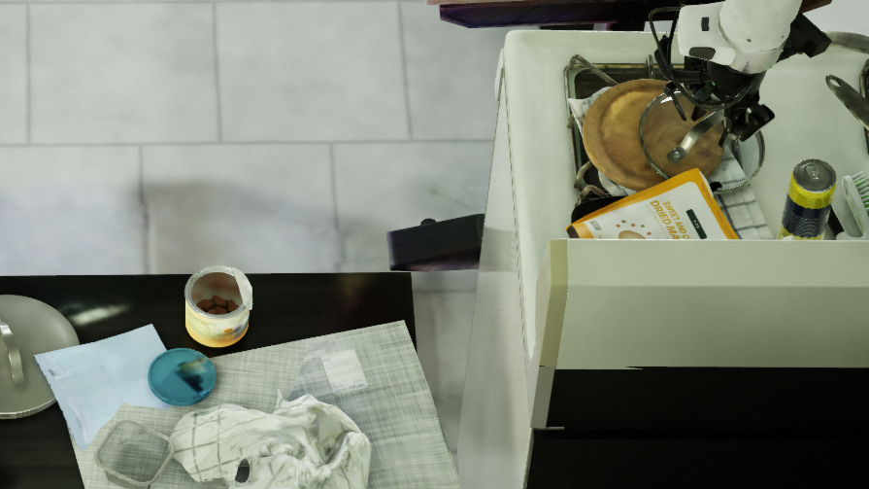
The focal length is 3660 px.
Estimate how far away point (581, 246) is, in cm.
426.5
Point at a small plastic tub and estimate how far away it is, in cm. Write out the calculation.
Position in the image: (132, 459)
Edge pixels: (105, 436), (161, 473)
Size in the image = √((161 - 105)² + (473 - 436)²) = 67 px
Real size ≈ 8.8 cm
Distance = focal length × real size / size in the image = 3660 × 8.8 / 67 = 480.7 cm
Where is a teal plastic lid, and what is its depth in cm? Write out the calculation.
Position in the image: (197, 372)
Edge pixels: (147, 377), (216, 377)
Size in the image = 216 - 147 = 69 px
Real size ≈ 8.7 cm
Distance = focal length × real size / size in the image = 3660 × 8.7 / 69 = 461.5 cm
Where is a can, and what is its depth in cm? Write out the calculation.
Position in the image: (814, 203)
Edge pixels: (786, 197), (831, 207)
Size in the image = √((831 - 786)² + (207 - 197)²) = 46 px
Real size ≈ 5.6 cm
Distance = focal length × real size / size in the image = 3660 × 5.6 / 46 = 445.6 cm
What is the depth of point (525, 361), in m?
4.51
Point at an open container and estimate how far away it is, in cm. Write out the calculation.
Position in the image: (205, 277)
Edge pixels: (218, 265), (218, 347)
Size in the image = 347 - 265 = 82 px
Real size ≈ 10.5 cm
Distance = focal length × real size / size in the image = 3660 × 10.5 / 82 = 468.7 cm
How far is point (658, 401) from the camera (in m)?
4.43
